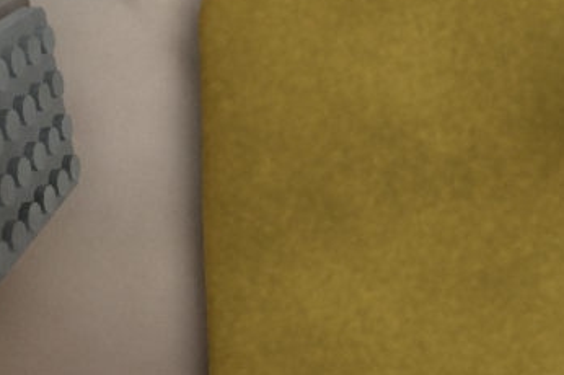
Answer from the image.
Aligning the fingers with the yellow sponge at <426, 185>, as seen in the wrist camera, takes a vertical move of 1.0in down.
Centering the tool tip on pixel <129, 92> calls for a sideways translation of 1.9in to the left.
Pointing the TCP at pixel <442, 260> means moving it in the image down.
